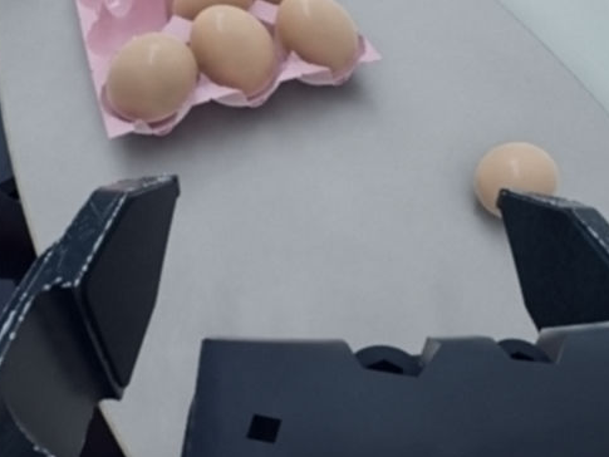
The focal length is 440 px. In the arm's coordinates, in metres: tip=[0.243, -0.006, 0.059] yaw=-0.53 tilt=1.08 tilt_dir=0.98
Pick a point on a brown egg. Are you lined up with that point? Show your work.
Brown egg: at (315, 35)
Where the gripper would land if it went straight down: (293, 296)
Error right in the picture ≈ 0.000 m
Error up in the picture ≈ 0.115 m
Picture right, in the arm's axes = (cos(yaw), sin(yaw)) = (cos(-0.53), sin(-0.53)) = (0.863, -0.506)
Picture up, in the arm's axes = (-sin(yaw), cos(yaw)) = (0.506, 0.863)
Move = error right * picture right + error up * picture up = 0.000 * (0.863, -0.506) + 0.115 * (0.506, 0.863) = (0.058, 0.099) m
New position = tip + move = (0.243, -0.006) + (0.058, 0.099) = (0.301, 0.093) m
Length of the move = sqrt(0.058^2 + 0.099^2) = 0.115 m
Lined up (within 0.02 m)? 0.115 >= 0.02, so no
